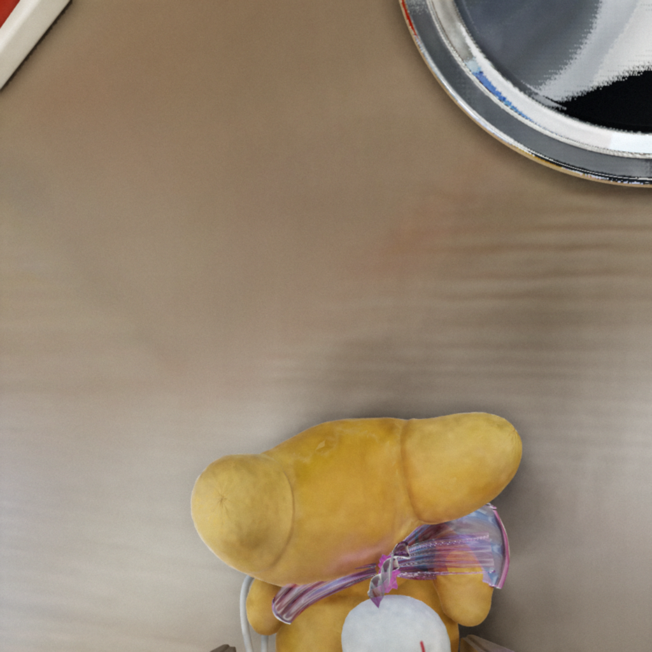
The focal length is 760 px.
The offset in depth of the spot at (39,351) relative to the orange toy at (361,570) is 4.5 centimeters.
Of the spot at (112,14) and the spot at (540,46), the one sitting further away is the spot at (112,14).
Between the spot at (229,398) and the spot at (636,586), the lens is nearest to the spot at (636,586).
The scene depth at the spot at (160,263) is 16.6 centimeters.
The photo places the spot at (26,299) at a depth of 17.8 centimeters.
